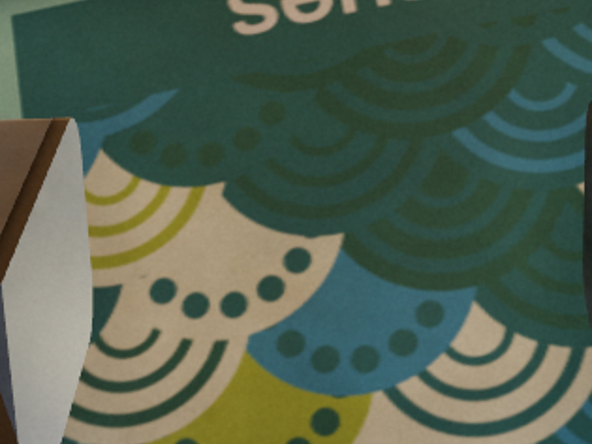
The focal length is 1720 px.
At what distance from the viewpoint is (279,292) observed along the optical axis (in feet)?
0.690

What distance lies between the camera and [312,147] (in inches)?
8.51

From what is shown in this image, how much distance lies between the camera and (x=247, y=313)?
0.690 ft

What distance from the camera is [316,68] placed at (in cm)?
22.0

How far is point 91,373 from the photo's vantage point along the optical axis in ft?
0.698

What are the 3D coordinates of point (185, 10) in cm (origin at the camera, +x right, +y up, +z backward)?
(-1.5, 2.8, -22.7)

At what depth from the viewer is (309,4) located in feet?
0.735

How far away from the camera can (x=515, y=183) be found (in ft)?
0.690

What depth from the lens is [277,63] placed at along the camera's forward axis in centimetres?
22.1

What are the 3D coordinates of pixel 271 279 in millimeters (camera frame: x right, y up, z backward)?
(-3, -7, -211)

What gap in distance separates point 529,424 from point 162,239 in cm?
5.1

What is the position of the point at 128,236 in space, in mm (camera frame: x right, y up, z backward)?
(-21, -2, -217)

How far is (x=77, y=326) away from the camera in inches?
6.08
